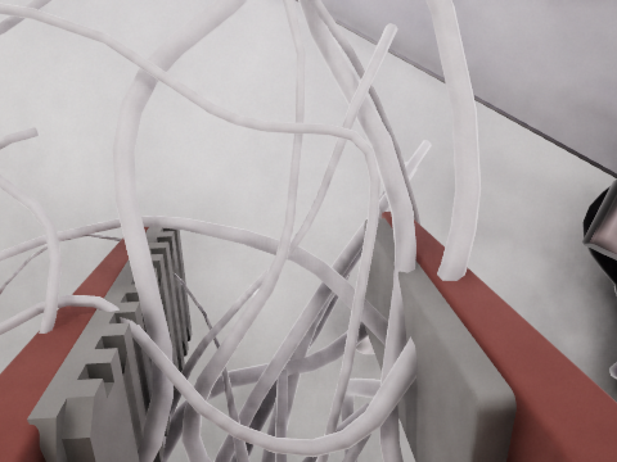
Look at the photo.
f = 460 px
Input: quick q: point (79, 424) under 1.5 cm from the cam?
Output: nope
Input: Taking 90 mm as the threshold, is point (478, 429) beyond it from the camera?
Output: nope
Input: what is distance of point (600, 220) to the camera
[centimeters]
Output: 9.4 cm
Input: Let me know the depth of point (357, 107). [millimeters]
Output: 61 mm
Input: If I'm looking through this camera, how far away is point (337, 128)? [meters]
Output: 0.052 m
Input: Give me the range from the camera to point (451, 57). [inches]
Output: 2.2 in
